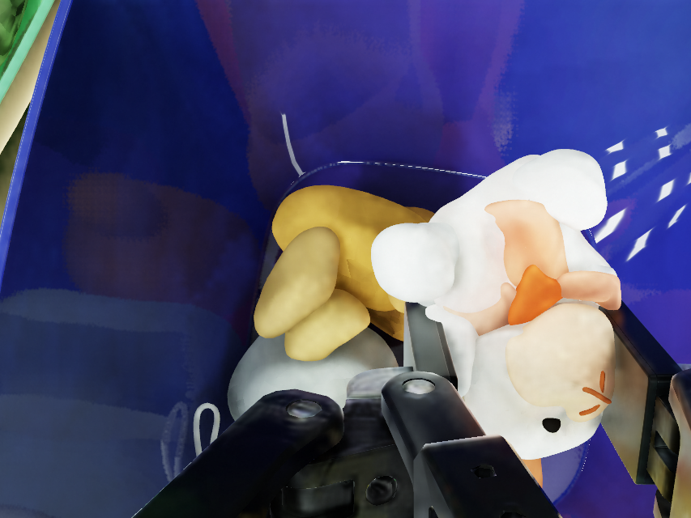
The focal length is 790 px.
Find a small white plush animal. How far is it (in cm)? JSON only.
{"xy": [526, 233], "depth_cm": 15.6}
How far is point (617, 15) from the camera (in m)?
0.21
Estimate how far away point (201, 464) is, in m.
0.10
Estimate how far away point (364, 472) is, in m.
0.12
